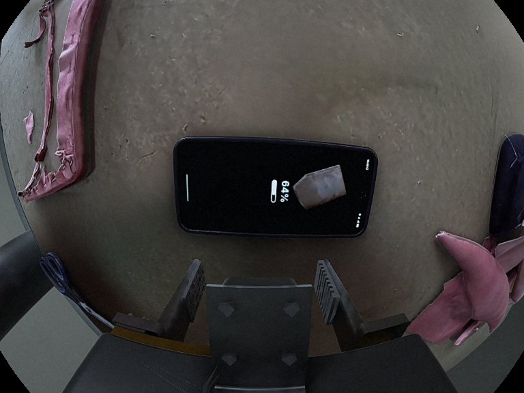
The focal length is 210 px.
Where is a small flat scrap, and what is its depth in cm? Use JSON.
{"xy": [331, 189], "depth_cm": 15.8}
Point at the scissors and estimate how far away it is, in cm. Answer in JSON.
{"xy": [63, 277], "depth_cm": 19.7}
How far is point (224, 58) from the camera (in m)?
0.145
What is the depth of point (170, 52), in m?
0.141
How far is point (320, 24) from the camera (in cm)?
13.6
